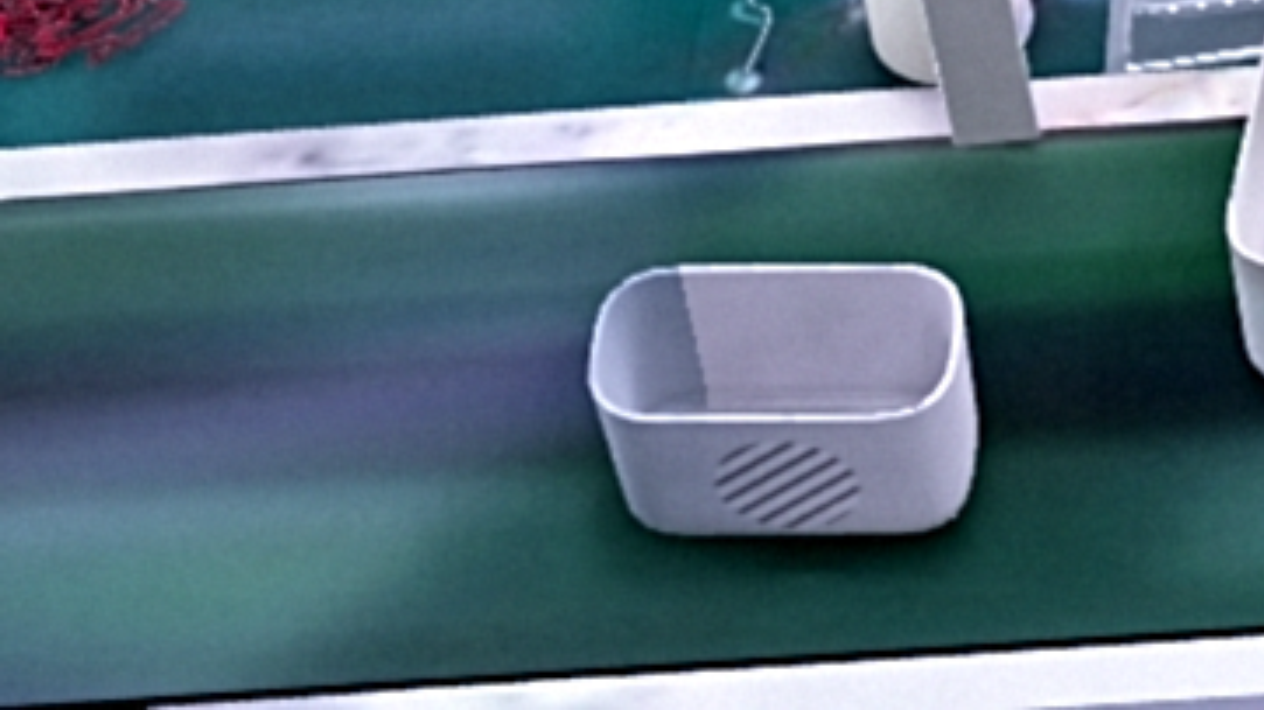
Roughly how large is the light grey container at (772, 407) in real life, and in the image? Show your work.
True span ≈ 21.9 cm
Opposite edges: (595, 400), (972, 400)
Span in pixels = 972 - 595 = 377 px
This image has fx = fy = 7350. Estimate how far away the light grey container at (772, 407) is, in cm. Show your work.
Depth = focal length · true span / span in pixels = 7350 · 21.9 / 377 = 427.0 cm
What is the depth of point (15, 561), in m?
4.28
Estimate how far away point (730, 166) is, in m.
4.45
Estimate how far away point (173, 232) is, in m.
4.45
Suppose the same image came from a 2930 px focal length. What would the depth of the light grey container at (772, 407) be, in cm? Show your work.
Depth = focal length · true span / span in pixels = 2930 · 21.9 / 377 = 170.2 cm
